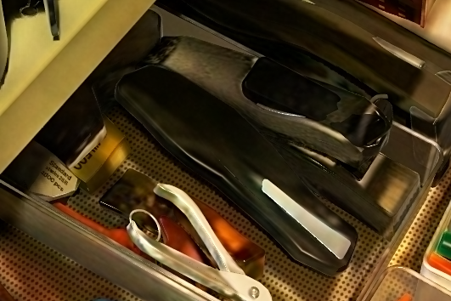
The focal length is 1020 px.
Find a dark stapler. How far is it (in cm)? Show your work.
Pixel: (321, 237)
Endpoints: (133, 71), (351, 257)
Size in the image = √((351 − 133)² + (257 − 71)²) = 287 px
True size ≈ 16.5 cm
Distance from the camera = focal length × true size ÷ size in the image = 1020 × 16.5 ÷ 287 = 58.6 cm
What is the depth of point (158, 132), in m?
0.576
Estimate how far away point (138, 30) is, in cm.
63.9
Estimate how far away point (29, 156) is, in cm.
57.8
